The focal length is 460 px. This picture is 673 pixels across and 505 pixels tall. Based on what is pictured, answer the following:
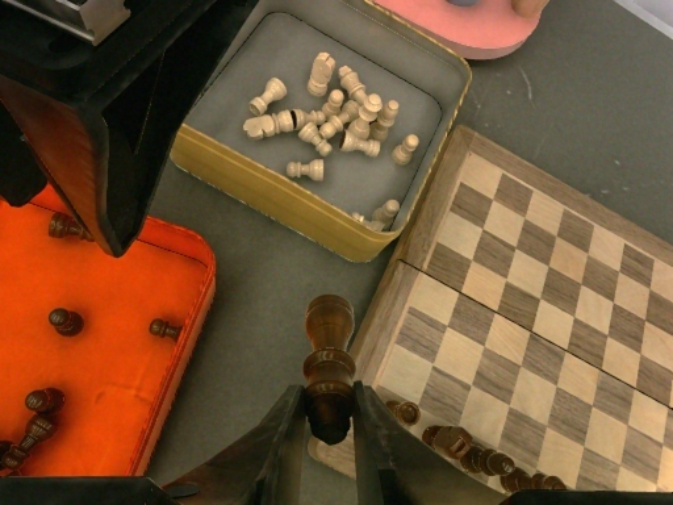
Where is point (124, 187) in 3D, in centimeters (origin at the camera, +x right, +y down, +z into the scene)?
(-6.1, -1.9, 13.1)

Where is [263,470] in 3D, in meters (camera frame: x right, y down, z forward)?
(-0.012, 0.036, 0.076)

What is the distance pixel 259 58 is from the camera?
0.39m

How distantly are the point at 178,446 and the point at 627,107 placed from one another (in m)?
0.54

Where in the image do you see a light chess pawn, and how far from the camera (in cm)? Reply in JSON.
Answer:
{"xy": [410, 142], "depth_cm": 36.2}

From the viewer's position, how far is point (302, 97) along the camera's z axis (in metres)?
0.38

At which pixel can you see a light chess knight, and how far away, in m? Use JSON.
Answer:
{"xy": [254, 130], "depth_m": 0.351}

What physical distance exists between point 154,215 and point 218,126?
0.281ft

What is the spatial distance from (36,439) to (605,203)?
0.49 metres

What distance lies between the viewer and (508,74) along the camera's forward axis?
46.2 centimetres

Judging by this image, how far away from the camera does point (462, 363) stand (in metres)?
0.32

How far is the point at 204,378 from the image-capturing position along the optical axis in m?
0.30

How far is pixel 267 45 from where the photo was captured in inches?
15.45

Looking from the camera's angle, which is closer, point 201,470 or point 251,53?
point 201,470

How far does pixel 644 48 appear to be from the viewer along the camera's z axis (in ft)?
1.75

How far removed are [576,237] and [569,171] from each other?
0.09 metres

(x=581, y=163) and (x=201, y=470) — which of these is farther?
(x=581, y=163)

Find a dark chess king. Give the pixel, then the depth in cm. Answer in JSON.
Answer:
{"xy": [324, 318], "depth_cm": 15.9}

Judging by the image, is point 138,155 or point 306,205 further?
point 306,205

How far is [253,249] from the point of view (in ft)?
1.10
